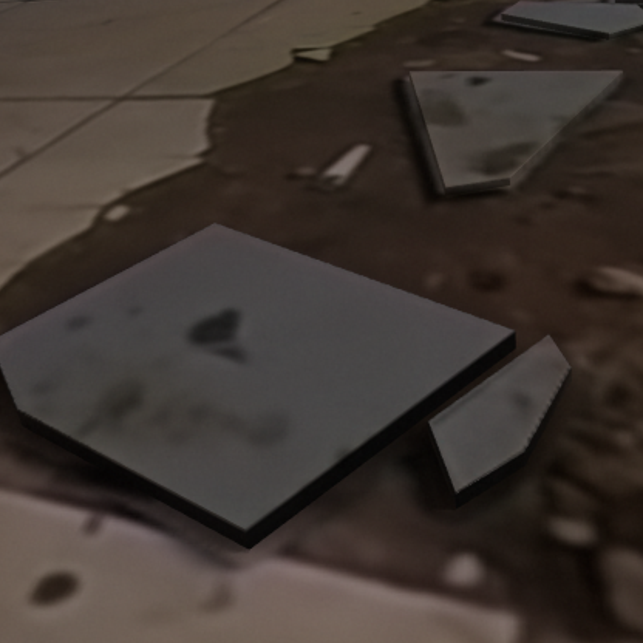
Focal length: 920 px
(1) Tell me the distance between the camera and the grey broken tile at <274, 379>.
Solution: 13.2 inches.
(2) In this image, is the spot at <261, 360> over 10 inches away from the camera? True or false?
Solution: True.
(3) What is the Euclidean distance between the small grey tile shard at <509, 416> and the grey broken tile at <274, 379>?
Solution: 3.4 inches.
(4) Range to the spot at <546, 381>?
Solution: 12.5 inches.
